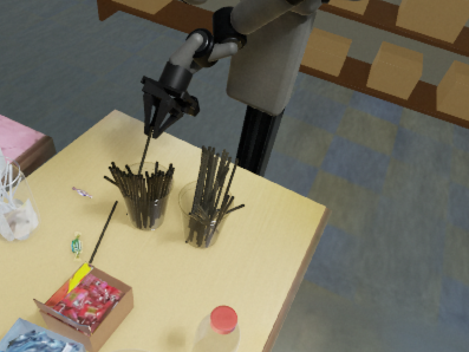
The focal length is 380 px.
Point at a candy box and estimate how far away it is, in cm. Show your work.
Location: (70, 332)
Edge pixels: (62, 285), (116, 329)
Apparent span = √((116 - 62)² + (329 - 285)²) = 70 px
Physical span ≈ 12.1 cm
Distance = focal length × physical span / apparent span = 380 × 12.1 / 70 = 65.7 cm
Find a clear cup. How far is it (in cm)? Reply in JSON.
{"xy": [196, 236], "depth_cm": 76.3}
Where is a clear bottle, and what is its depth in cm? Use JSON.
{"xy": [217, 349], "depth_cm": 54.8}
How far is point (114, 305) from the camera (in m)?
0.646
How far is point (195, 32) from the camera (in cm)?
71.2
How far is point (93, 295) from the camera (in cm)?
65.6
